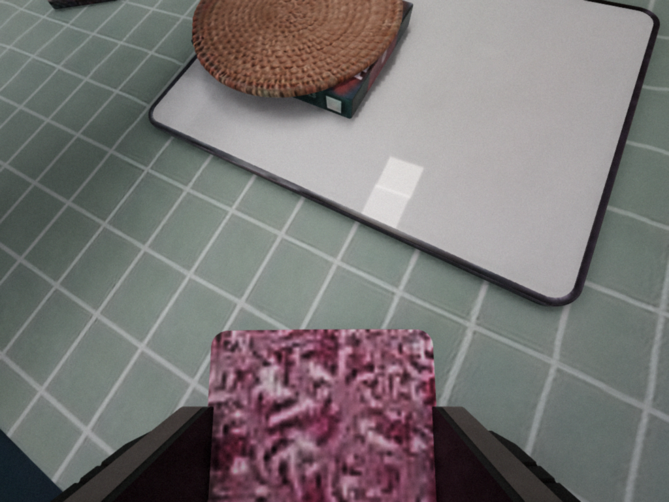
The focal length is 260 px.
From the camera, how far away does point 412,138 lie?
0.16 metres

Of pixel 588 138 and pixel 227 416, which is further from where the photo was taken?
pixel 588 138

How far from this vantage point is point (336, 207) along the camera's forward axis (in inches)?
6.05

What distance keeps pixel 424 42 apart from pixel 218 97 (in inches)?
6.07

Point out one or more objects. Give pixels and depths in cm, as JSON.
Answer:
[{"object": "whiteboard", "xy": [468, 145], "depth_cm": 15.8}]

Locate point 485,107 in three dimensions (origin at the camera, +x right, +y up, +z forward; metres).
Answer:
(0.096, 0.091, 0.165)

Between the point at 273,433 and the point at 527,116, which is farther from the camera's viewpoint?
the point at 527,116

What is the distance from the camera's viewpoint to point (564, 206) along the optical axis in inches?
5.55

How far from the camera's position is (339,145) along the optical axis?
0.549 feet

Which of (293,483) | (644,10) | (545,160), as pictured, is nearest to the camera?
(293,483)

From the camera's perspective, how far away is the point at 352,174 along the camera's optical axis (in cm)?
16.0

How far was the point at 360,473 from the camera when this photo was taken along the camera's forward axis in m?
0.06

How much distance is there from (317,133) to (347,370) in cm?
15.2

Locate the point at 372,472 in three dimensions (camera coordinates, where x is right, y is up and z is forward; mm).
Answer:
(9, -53, 62)

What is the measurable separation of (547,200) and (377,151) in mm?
98

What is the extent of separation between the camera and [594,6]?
18.2cm

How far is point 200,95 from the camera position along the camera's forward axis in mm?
193

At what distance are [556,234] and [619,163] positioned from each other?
2.32 inches
